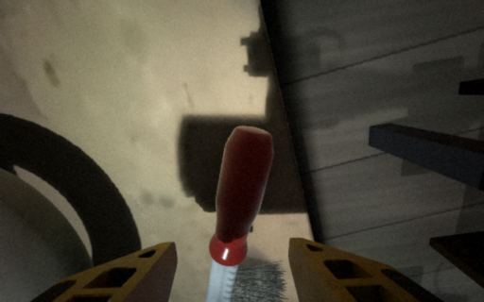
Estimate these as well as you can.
point [25, 225] offset from gripper (L/R)	Left by 105 mm
fingertip aim correction toward the wire brush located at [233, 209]	Right by 1 mm; up by 3 mm
forward distance from fingertips along the tool axis to point [233, 134]	38 mm
gripper-frame vertical shift to point [233, 134]	Up by 46 mm
measured fingertip distance to point [385, 140]	377 mm
